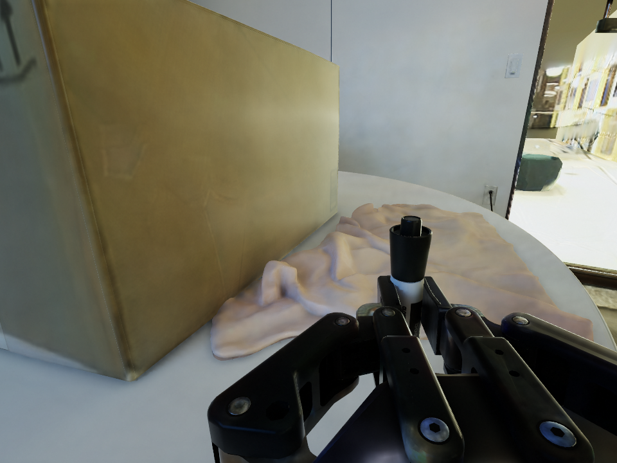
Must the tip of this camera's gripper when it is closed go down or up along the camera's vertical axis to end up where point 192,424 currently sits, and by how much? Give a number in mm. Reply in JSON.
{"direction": "down", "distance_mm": 89}

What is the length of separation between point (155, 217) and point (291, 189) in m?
0.22

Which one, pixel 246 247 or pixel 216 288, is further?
pixel 246 247

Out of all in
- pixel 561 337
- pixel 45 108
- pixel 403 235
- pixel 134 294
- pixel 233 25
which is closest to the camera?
pixel 561 337

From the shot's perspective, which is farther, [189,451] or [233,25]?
[233,25]

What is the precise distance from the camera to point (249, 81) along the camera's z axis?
32.1 cm

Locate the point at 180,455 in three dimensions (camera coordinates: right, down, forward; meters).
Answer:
(-0.072, 0.128, 0.189)

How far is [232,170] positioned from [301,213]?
17.4cm

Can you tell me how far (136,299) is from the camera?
0.24 meters

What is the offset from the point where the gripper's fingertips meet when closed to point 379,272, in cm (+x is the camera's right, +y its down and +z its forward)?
(3.5, 1.6, 21.0)

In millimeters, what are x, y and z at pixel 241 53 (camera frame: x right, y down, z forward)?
(-62, -167, 304)

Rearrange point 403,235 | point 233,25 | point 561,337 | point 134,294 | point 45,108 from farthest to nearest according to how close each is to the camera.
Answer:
point 233,25, point 134,294, point 45,108, point 403,235, point 561,337

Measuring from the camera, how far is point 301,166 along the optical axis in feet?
1.50

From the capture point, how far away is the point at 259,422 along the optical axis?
0.244 ft

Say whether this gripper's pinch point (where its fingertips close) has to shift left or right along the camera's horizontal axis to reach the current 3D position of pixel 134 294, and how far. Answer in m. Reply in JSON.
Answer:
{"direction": "left", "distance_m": 0.172}

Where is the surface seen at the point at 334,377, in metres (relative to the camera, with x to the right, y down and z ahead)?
(0.010, 0.053, 0.115)

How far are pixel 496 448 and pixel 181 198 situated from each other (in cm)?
25.1

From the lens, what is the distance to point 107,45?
194 millimetres

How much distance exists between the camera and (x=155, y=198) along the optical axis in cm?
24.0

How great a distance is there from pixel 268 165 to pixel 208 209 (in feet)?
0.36

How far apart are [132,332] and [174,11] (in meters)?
0.23

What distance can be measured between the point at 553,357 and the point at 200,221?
0.26 meters

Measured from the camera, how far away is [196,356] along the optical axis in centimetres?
26.6

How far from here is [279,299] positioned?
327 millimetres

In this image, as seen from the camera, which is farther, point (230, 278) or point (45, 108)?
point (230, 278)

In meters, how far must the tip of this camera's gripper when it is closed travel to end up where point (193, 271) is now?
0.19

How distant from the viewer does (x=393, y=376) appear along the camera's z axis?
0.08 meters
